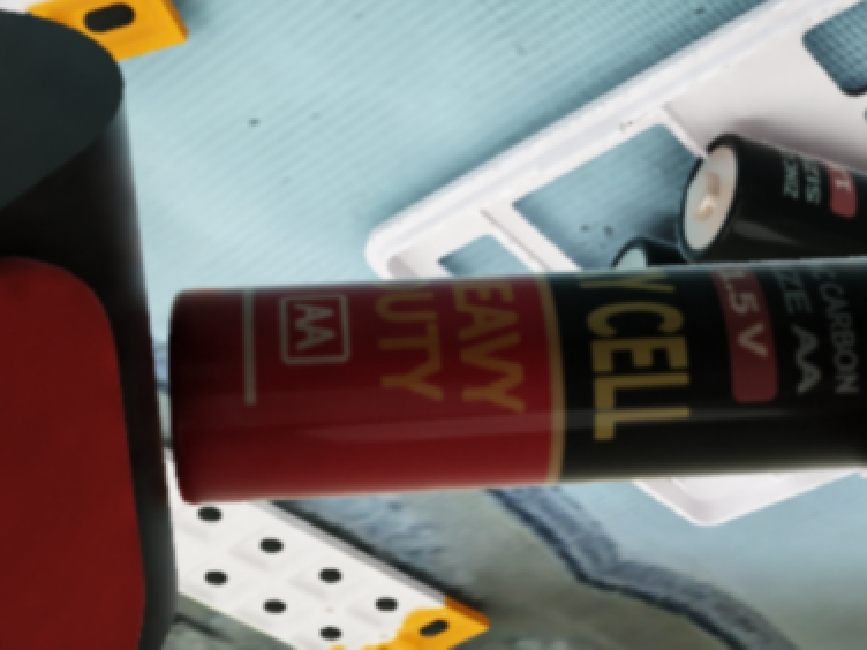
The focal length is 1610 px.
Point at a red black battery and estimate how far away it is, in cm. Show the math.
Pixel: (496, 420)
Endpoints: (543, 272), (554, 485)
Size in pixels = √((554 - 543)² + (485 - 272)²) = 213 px
True size ≈ 1.4 cm
Depth = focal length × true size / size in pixels = 1610 × 1.4 / 213 = 10.6 cm
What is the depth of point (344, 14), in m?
0.160
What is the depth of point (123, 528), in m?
0.091
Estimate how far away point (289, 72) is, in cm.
16.6
